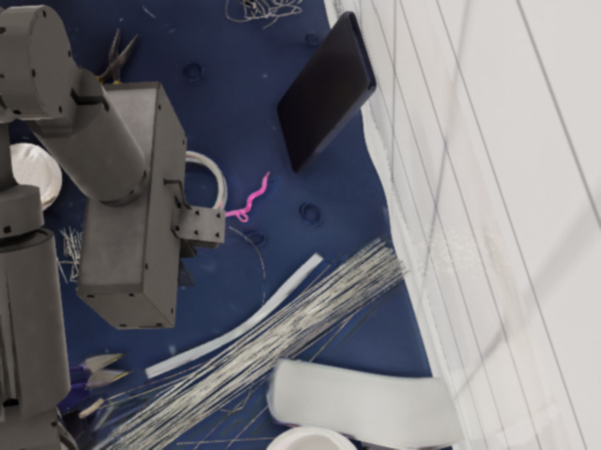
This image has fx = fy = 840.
[INFO] distance from camera to the pink wavy strand at pixel [238, 213]: 82 cm
[INFO] the black phone at pixel [322, 99] depth from viewpoint: 76 cm
[INFO] the white strip at pixel [305, 271] depth (from camera): 79 cm
[INFO] far object the white ring at pixel [189, 156] vs the spot at pixel [34, 352]: the white ring at pixel [189, 156]
